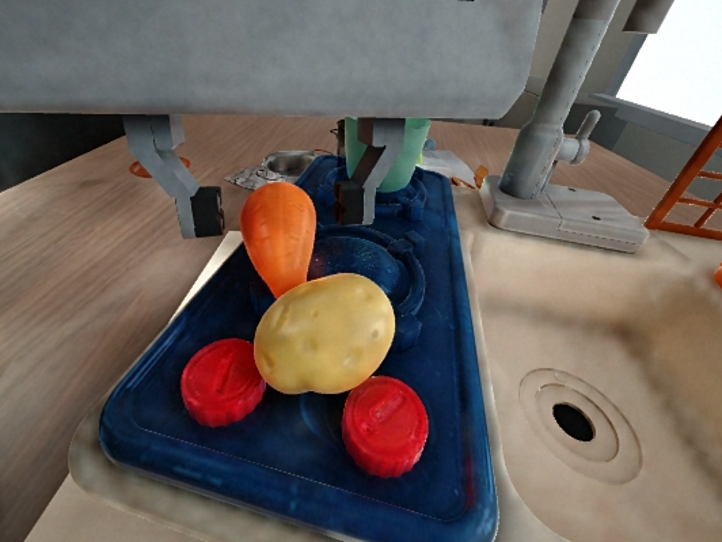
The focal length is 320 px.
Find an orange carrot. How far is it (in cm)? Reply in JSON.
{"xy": [268, 232], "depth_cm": 12.1}
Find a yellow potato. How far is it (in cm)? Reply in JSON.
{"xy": [356, 315], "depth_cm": 8.9}
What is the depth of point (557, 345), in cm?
20.4
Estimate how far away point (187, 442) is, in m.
0.088
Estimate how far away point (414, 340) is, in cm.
12.0
